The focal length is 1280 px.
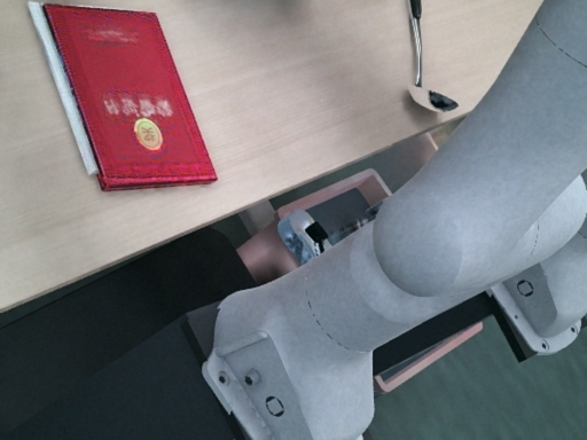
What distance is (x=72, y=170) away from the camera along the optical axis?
1.331m

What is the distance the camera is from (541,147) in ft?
3.445

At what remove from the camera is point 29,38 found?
1373 mm

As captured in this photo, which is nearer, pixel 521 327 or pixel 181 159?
pixel 181 159

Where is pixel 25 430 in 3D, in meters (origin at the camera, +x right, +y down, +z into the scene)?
(-0.331, 0.260, 1.582)

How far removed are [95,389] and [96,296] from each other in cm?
52.9

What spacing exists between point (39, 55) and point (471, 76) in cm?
75.5

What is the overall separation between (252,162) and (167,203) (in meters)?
0.155

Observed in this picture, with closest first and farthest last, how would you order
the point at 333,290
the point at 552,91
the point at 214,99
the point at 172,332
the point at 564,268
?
the point at 552,91 < the point at 333,290 < the point at 172,332 < the point at 214,99 < the point at 564,268

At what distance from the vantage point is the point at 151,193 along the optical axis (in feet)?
4.554

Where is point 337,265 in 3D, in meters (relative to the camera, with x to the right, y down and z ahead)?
(0.042, 0.043, 1.228)

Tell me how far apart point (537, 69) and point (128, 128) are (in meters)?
0.518

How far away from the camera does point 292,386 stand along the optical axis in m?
1.281

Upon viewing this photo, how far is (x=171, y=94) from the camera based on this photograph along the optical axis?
4.779ft

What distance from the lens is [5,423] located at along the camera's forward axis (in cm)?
179.1

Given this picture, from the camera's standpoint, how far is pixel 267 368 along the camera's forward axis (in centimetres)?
129.2

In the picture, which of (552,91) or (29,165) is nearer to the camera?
(552,91)
